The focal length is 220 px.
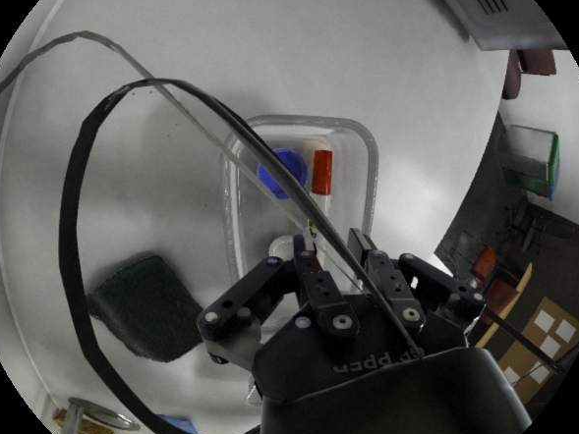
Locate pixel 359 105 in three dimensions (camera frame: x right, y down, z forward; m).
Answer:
(0.065, -0.103, 0.182)

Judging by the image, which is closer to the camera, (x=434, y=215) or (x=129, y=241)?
(x=129, y=241)

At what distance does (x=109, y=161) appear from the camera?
14.1 cm

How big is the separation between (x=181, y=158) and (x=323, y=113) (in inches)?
4.92

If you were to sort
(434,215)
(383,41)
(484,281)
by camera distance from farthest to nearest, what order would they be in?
(484,281)
(434,215)
(383,41)

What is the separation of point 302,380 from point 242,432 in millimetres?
669

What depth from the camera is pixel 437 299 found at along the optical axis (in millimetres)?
91

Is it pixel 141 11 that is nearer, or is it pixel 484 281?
pixel 141 11

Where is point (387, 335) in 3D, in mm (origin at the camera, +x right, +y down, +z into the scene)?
(35, 43, 67)

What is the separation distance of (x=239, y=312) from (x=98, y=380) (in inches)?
17.69

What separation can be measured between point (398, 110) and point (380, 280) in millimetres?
186

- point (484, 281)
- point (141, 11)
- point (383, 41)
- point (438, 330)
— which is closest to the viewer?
point (438, 330)

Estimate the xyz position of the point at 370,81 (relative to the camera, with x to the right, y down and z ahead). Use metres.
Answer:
(0.077, -0.128, 0.175)

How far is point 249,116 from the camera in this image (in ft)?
0.534

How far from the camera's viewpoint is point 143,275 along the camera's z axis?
0.567 ft

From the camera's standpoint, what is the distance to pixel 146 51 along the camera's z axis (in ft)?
0.386

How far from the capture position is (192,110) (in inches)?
5.85

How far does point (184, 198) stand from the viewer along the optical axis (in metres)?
0.172

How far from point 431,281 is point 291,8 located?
0.227 m

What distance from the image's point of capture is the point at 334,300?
0.258ft

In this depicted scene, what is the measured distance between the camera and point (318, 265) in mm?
111

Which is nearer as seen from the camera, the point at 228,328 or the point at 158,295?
the point at 228,328

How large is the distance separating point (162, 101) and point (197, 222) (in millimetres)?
106
